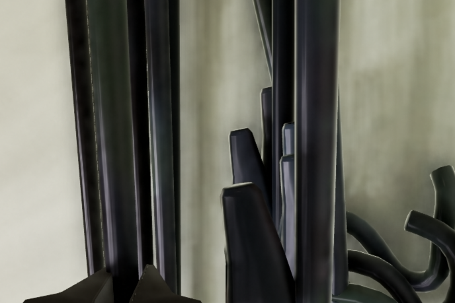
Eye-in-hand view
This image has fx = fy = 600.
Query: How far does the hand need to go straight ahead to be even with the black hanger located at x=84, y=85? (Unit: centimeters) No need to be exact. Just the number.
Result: 8
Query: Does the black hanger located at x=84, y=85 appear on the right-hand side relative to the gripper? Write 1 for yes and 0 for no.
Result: 0
